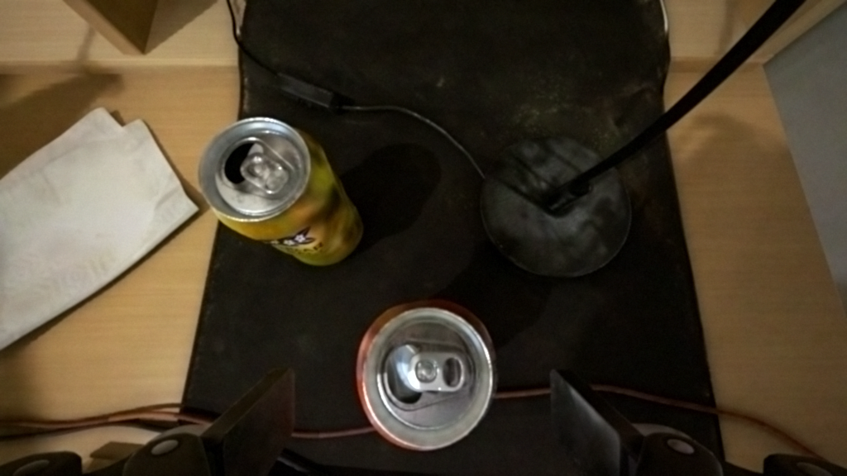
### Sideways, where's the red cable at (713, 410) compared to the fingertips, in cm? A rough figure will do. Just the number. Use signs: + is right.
22

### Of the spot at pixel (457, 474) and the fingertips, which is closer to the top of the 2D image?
the fingertips

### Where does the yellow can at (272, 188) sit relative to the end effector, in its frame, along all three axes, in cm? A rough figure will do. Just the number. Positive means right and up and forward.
(-7, 8, 4)

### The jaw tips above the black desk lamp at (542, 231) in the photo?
no

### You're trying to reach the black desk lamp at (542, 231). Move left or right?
right

